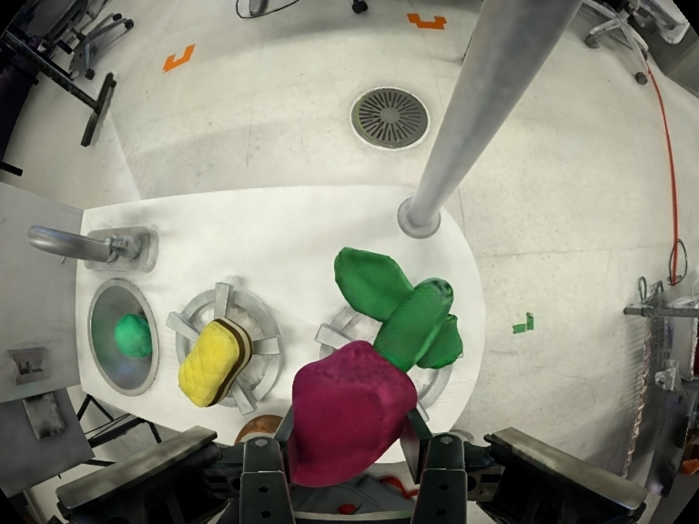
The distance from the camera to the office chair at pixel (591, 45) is 730 millimetres.
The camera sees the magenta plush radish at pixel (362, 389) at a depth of 103 millimetres.
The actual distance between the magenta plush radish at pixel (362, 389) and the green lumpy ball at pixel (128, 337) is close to 371 millimetres.
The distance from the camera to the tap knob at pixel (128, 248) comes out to 267 millimetres.
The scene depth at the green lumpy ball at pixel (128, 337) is 302 millimetres.
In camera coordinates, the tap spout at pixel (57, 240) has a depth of 154 millimetres.
